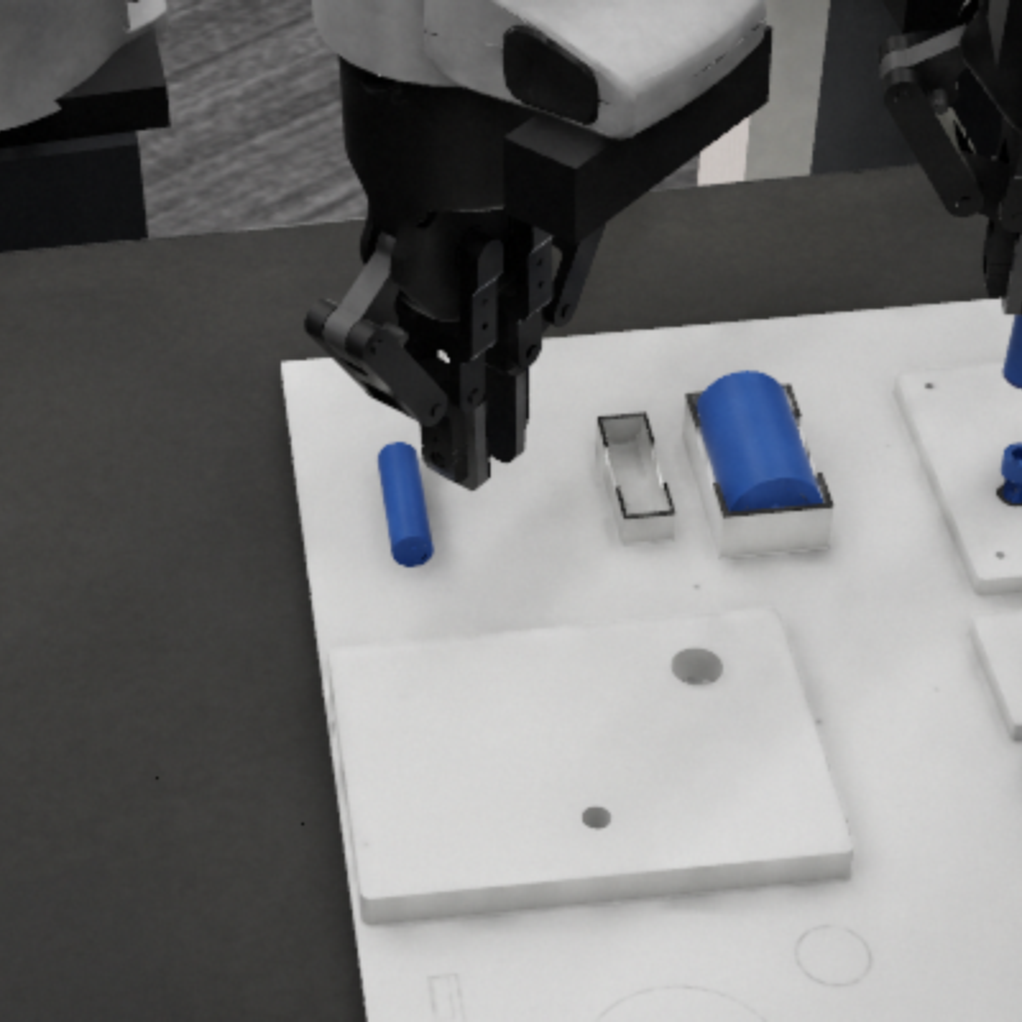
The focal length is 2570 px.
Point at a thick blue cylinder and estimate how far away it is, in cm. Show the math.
Location: (770, 453)
Endpoints: (710, 461), (799, 429)
Span in pixels = √((799 − 710)² + (461 − 429)²) = 95 px
Actual span ≈ 3.3 cm
Distance from the camera = focal length × actual span ÷ span in pixels = 2570 × 3.3 ÷ 95 = 89.3 cm
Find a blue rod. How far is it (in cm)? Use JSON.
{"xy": [407, 491], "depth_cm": 90.1}
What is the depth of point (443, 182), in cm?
74.7
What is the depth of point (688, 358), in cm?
97.1
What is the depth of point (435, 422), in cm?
81.3
